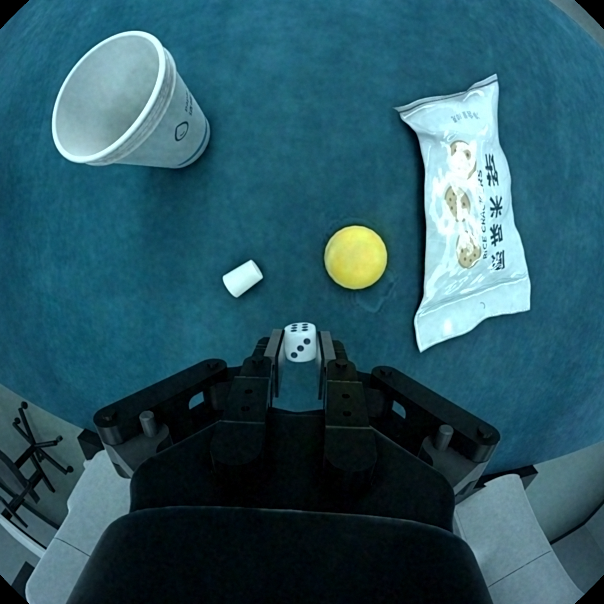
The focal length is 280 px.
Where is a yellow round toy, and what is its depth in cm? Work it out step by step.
Pixel: (356, 257)
Edges: (341, 285), (369, 229)
Apparent span = √((369 − 341)² + (285 − 229)²) = 63 px
True span ≈ 4.6 cm
Depth = focal length × true span / apparent span = 280 × 4.6 / 63 = 20.4 cm
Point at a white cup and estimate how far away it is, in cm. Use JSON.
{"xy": [138, 118], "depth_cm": 8.8}
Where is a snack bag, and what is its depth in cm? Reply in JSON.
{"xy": [460, 217], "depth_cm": 17.1}
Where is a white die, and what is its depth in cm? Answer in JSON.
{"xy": [303, 337], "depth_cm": 14.7}
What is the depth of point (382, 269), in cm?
19.5
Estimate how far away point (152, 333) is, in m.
0.227
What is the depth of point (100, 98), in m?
0.107
